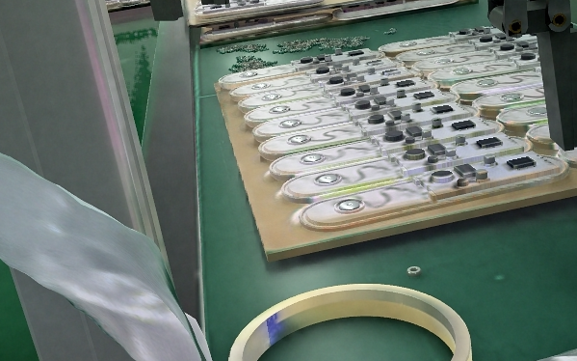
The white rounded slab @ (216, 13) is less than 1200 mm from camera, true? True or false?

True.

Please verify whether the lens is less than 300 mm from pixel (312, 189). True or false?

False.

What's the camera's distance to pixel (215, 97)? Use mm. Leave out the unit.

695

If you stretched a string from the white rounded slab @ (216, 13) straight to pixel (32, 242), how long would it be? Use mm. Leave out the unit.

726

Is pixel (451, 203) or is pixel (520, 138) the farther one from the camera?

pixel (520, 138)

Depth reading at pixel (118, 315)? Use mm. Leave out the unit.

197

